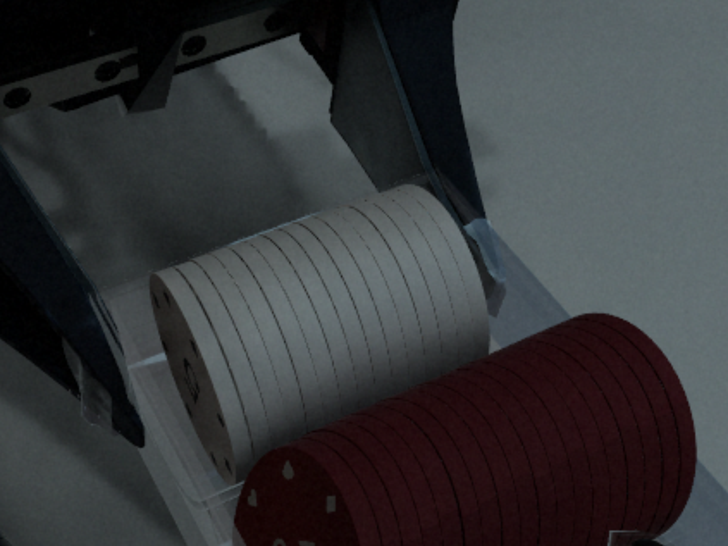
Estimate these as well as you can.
Looking at this photo, what's the depth of the spot at pixel (245, 345)? Report lengths in mm.
191
does the spot at pixel (155, 173) exceed 600 mm in distance from the camera
Return a boolean.
False
How far are the spot at pixel (615, 188) and the spot at pixel (190, 409) from each other? Report lengths in mm.
172
What is the Euclidean distance between the spot at pixel (155, 173) and the spot at pixel (12, 26)? Report lengths in mm.
102
Distance of the spot at pixel (615, 188) from the lens? Report lengths in mm.
349
Guess how far the spot at pixel (78, 307) is from the lens. Report lengths in mm.
212
